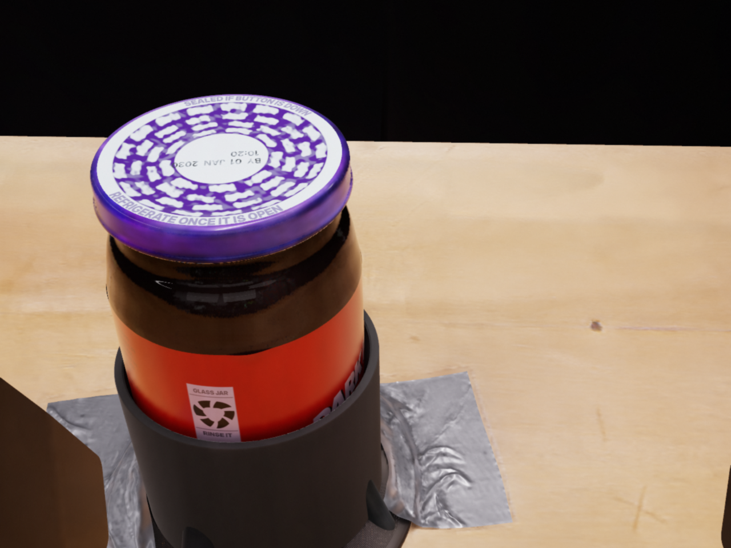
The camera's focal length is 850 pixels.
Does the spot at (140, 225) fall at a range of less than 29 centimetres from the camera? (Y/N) Y
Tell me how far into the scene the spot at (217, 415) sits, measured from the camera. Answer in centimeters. 22.6
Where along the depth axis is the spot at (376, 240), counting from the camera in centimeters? 41.1
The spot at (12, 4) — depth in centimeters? 71.3
